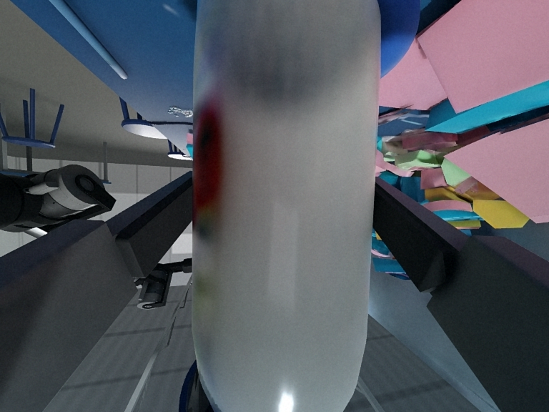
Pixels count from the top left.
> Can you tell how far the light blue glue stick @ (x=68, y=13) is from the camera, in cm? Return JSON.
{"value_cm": 11.6}
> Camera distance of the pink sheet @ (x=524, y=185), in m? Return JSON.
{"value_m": 0.228}
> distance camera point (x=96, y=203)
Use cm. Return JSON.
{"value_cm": 37.7}
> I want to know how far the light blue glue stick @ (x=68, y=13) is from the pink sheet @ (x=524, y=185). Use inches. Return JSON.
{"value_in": 17.9}
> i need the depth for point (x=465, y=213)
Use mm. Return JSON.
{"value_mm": 285}
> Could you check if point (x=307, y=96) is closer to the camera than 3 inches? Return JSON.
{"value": true}
